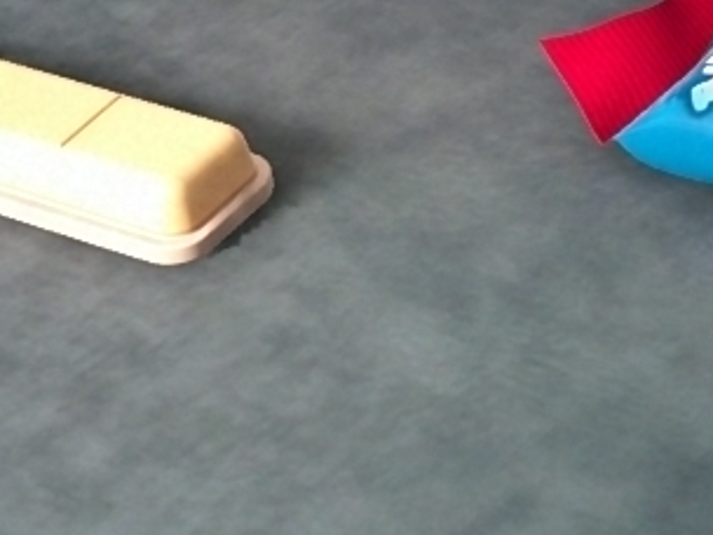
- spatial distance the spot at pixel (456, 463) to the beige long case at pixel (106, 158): 16.1 centimeters.
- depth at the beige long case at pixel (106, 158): 114.2 centimeters.
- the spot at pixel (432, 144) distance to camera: 117.5 centimeters.
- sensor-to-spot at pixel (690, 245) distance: 112.0 centimeters.
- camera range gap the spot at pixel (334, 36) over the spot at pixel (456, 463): 18.1 centimeters.
